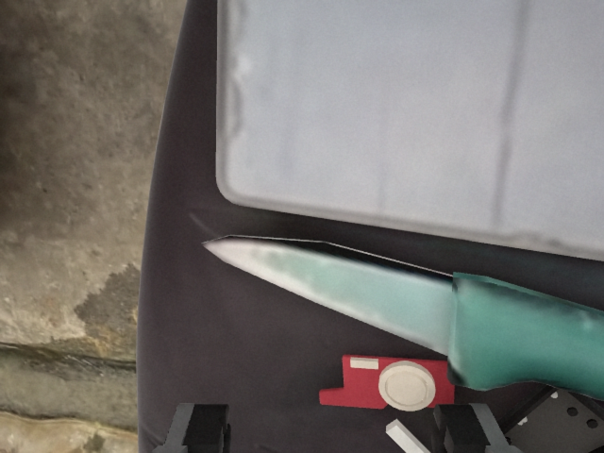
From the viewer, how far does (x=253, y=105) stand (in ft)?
0.390

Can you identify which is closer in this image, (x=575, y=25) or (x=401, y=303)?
(x=575, y=25)

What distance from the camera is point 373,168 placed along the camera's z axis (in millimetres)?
118

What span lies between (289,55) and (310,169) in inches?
1.16

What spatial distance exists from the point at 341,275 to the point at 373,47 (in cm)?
6.3

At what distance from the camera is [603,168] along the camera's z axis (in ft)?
0.349

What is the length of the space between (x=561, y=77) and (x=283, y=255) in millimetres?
84

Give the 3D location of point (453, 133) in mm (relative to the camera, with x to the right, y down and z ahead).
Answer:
(38, -23, 111)

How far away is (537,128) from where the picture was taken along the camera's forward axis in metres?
0.107

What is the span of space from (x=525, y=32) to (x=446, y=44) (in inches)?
0.66

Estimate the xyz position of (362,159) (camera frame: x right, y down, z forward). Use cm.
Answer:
(1.6, -1.8, 11.8)

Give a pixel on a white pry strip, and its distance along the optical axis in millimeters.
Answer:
(396, 435), 154 millimeters

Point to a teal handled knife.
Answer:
(528,335)

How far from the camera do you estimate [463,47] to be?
104 mm

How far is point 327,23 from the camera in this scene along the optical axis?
4.28 inches

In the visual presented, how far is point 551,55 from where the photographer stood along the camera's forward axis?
10.1 cm

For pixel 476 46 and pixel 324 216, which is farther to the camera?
pixel 324 216

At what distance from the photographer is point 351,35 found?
108 mm
